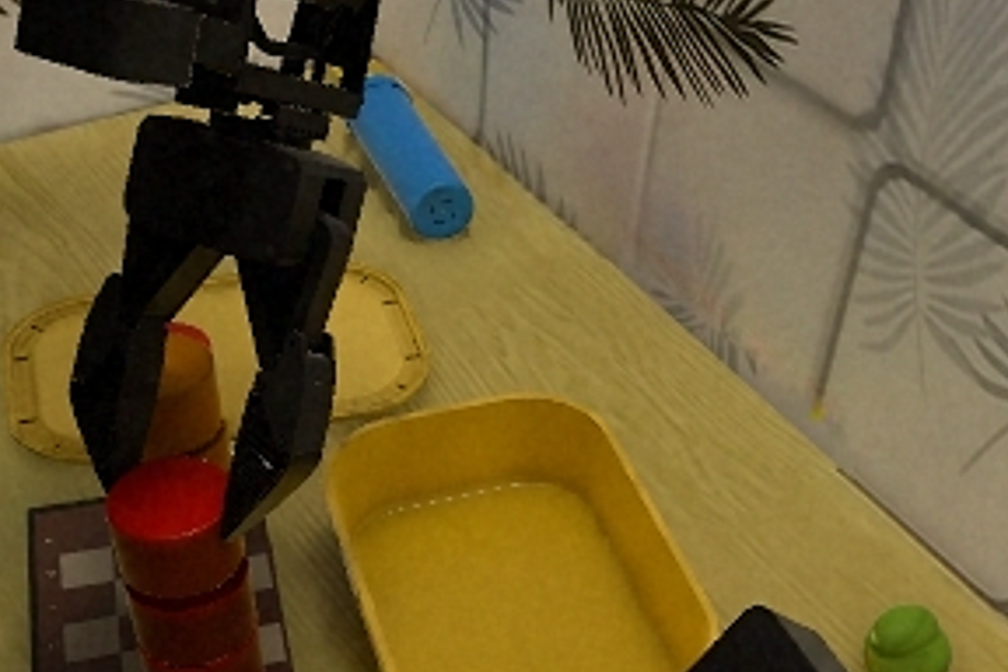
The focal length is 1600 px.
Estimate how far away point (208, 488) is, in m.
0.696
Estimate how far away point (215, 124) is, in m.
0.654
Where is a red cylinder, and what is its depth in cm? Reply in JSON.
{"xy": [173, 512], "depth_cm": 68.3}
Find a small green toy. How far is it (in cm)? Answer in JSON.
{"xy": [915, 635], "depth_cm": 83.0}
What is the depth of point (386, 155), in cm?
115.1
